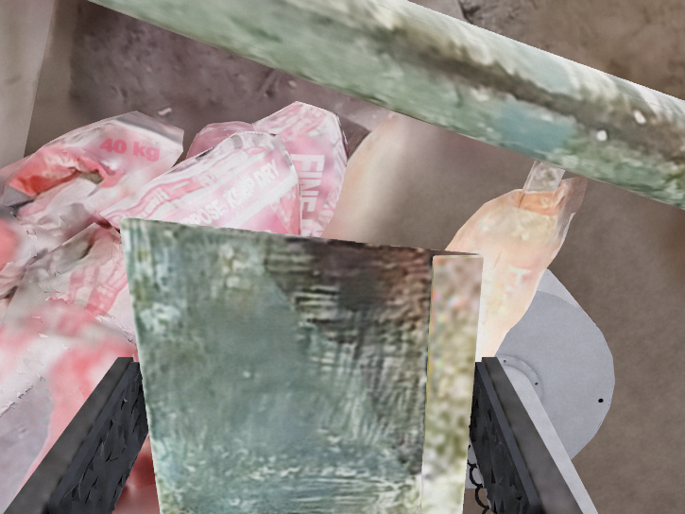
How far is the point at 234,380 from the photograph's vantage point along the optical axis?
0.532 feet

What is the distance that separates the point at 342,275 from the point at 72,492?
7.4 centimetres

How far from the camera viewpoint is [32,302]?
91.5 centimetres

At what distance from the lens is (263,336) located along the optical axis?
15.7cm

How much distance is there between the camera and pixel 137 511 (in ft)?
3.83

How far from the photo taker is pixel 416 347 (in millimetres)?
159

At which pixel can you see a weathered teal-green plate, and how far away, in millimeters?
(286, 426), 168 millimeters

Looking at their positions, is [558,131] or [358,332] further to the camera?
[558,131]

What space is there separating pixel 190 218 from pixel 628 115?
2.785 ft

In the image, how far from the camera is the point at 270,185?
108.1cm

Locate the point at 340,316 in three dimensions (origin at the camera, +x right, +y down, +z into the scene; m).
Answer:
(0.000, 0.015, 0.155)

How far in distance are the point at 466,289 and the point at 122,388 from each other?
8.7 centimetres

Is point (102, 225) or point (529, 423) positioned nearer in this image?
point (529, 423)

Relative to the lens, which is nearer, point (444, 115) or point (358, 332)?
point (358, 332)

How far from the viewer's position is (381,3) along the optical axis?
220mm

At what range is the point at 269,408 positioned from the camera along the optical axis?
0.543ft

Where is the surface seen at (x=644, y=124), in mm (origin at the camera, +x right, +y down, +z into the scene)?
(110, -48, 228)

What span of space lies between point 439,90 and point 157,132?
1050 millimetres
